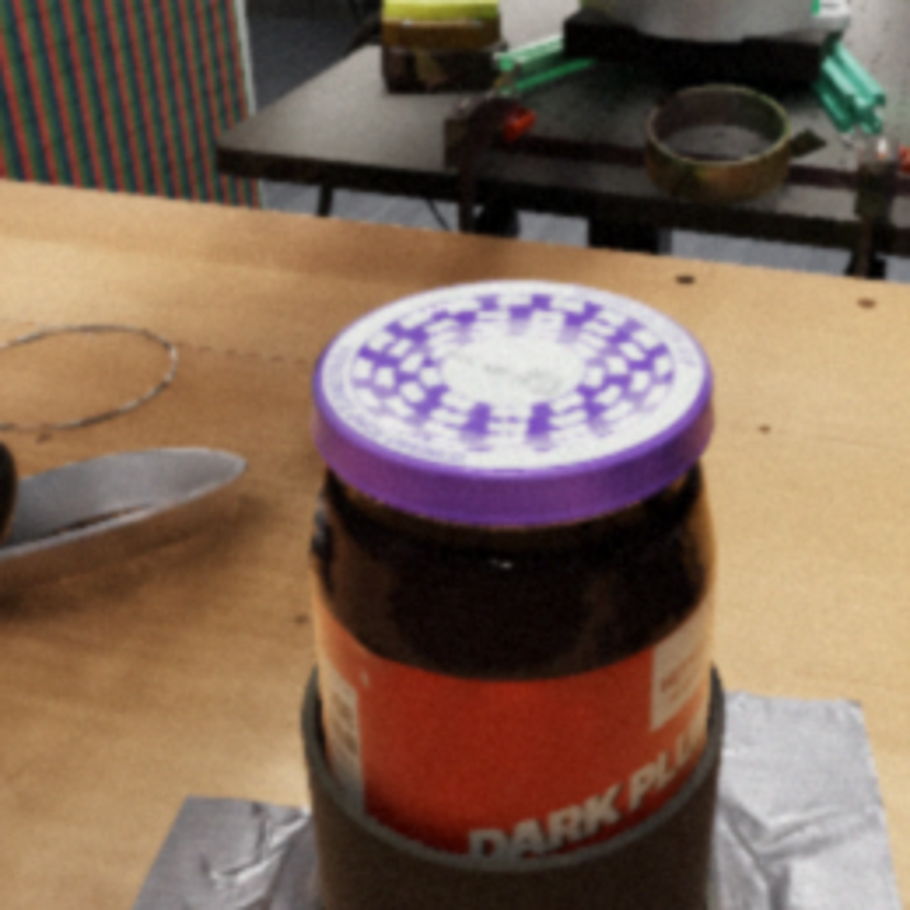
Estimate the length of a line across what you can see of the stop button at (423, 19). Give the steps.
Actual size ≈ 8.2 cm
Endpoints: (382, 19), (500, 19)
Size in the image = 500 - 382 = 118 px
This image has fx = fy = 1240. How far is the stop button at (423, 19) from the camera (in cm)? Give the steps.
Distance from the camera = focal length · actual size / size in the image = 1240 · 8.2 / 118 = 86.2 cm
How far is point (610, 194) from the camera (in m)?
0.704
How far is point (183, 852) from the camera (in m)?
0.282
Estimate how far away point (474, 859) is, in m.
0.203
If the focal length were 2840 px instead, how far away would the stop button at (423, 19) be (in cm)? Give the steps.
Distance from the camera = focal length · actual size / size in the image = 2840 · 8.2 / 118 = 197.4 cm
